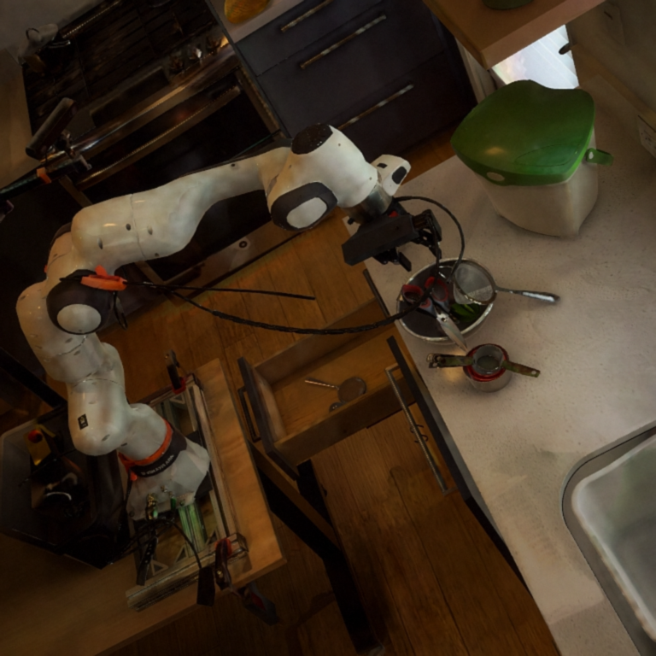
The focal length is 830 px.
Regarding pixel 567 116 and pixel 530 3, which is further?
pixel 567 116

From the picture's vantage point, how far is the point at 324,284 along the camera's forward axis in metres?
3.176

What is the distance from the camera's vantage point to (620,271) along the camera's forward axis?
1563 mm

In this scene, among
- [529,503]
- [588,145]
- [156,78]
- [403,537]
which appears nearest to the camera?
[529,503]

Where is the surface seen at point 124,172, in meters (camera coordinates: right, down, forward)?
(-0.708, -0.538, 2.868)

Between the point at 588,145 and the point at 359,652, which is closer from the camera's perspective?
the point at 588,145

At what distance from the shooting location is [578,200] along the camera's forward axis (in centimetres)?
156.8

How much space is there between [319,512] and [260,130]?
136.5cm

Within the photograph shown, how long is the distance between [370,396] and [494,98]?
715mm

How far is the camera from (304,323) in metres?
3.100

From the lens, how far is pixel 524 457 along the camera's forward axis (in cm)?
142.6

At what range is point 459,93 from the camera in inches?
125.06

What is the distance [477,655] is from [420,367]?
0.974 metres

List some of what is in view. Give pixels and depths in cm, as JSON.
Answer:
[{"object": "drawer", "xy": [339, 59], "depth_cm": 291.7}, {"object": "conical strainer", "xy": [470, 278], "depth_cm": 158.3}, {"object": "white bin", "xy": [541, 171], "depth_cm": 149.1}]

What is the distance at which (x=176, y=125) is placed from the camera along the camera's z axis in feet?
9.032

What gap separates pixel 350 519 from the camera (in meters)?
2.547

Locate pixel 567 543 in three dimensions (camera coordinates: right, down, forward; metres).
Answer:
(0.381, 0.343, 1.312)

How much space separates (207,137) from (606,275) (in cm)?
171.3
